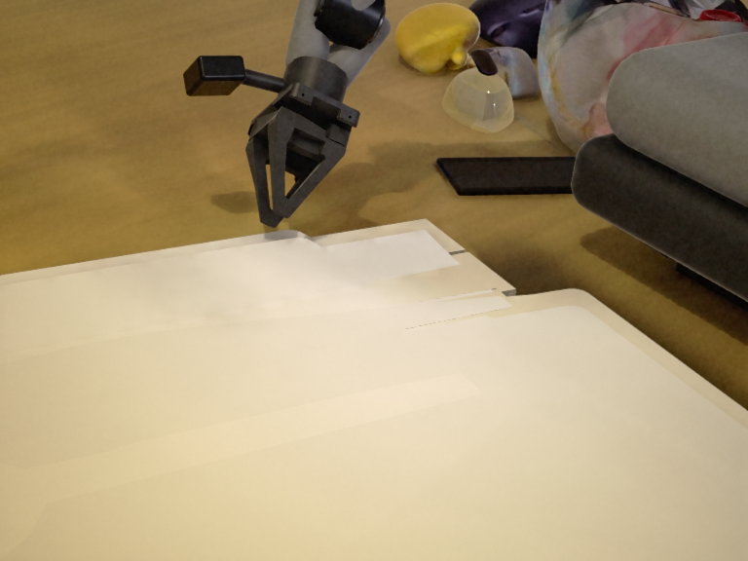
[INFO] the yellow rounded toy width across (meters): 0.09
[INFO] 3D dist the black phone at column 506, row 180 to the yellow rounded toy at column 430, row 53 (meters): 0.31
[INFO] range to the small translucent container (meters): 1.58
